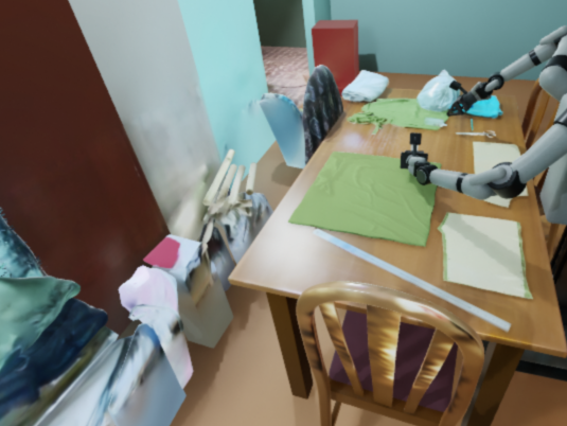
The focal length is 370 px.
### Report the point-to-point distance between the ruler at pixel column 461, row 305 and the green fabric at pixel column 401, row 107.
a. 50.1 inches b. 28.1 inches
a

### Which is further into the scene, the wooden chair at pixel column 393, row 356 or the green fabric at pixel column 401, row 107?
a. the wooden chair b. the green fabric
b

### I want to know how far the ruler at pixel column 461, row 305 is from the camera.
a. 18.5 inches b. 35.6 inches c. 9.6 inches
b

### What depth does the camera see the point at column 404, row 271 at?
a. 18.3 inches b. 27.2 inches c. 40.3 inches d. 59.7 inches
c

